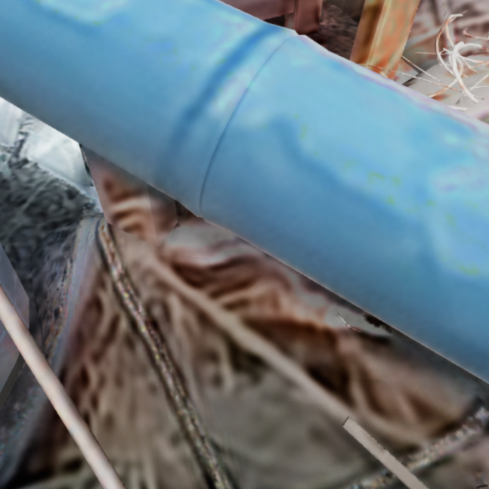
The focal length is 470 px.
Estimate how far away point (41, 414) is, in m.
0.25
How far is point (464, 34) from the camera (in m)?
0.35
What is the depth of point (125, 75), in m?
0.15
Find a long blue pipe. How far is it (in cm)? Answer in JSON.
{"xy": [478, 257], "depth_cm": 12.7}
